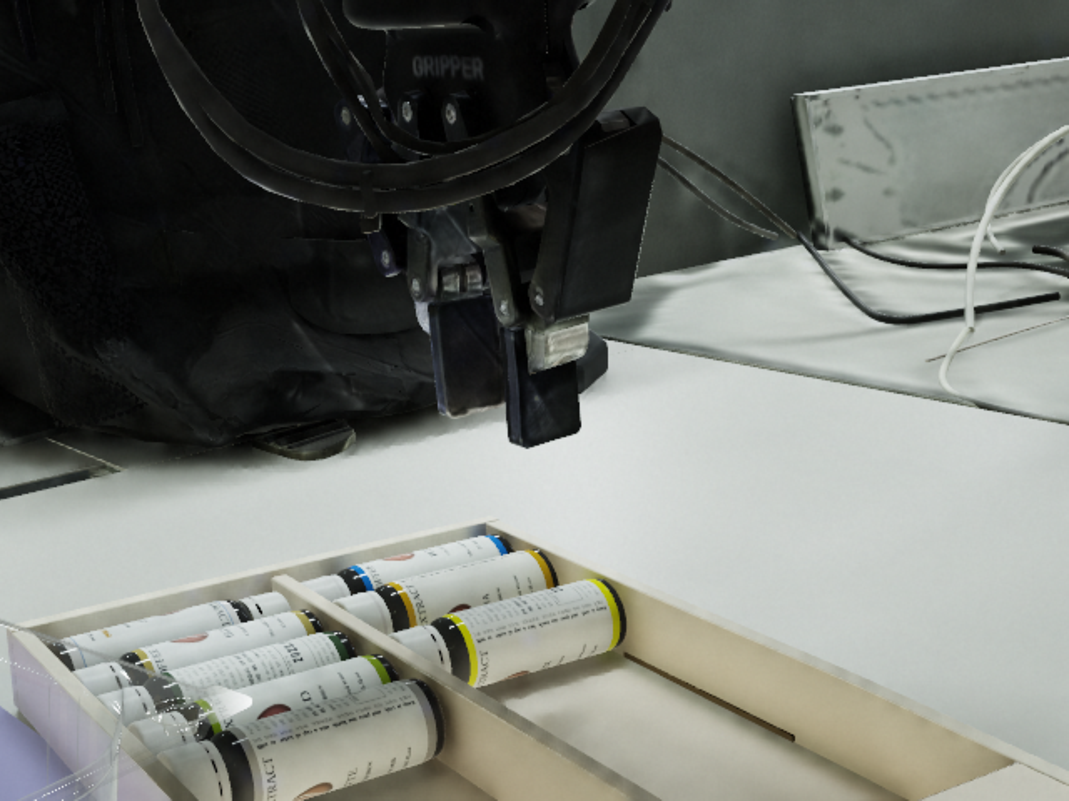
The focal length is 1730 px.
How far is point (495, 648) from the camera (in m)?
0.523
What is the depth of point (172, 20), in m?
0.863
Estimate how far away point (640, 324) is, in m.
1.071
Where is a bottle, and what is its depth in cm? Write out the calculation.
Pixel: (558, 634)
Edge pixels: (521, 595), (540, 669)
Size in pixels = sqrt((540 - 521)^2 + (669 - 595)^2) = 76 px
Physical size ≈ 2.3 cm
Distance from the camera = focal length * physical size / size in pixels = 1730 * 2.3 / 76 = 52.4 cm
